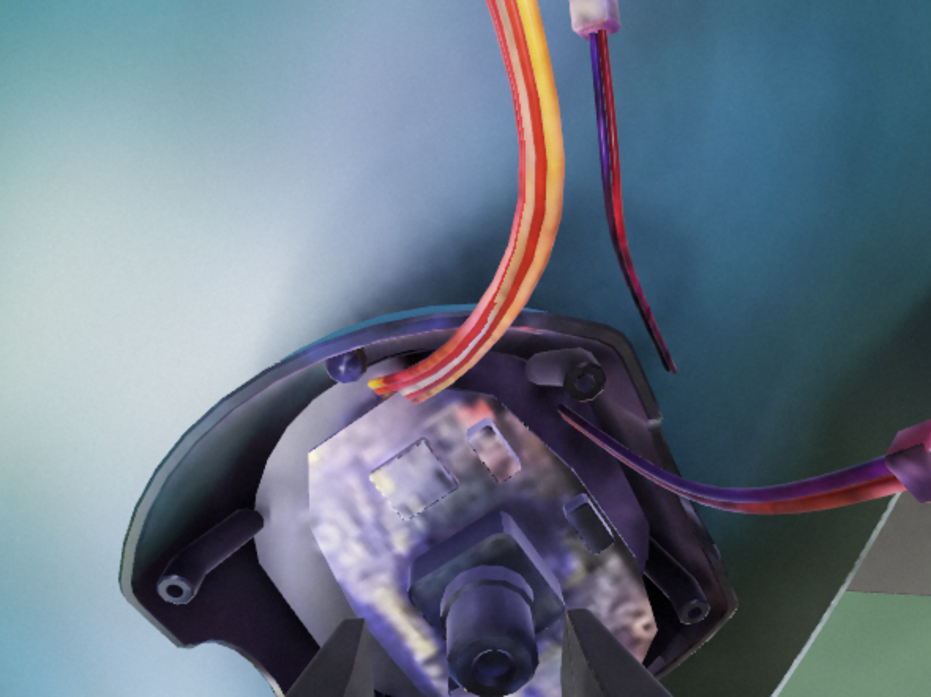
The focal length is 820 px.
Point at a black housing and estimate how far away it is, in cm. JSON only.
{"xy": [223, 486], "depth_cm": 13.0}
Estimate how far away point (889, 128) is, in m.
0.128
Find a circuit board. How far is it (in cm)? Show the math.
Pixel: (524, 533)
Edges: (370, 632), (582, 481)
Apparent size = √((582 - 370)² + (632 - 481)²) = 260 px
Real size ≈ 4.1 cm
Depth = focal length · real size / apparent size = 820 · 4.1 / 260 = 12.9 cm
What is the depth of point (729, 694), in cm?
16.7
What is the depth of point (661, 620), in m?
0.144
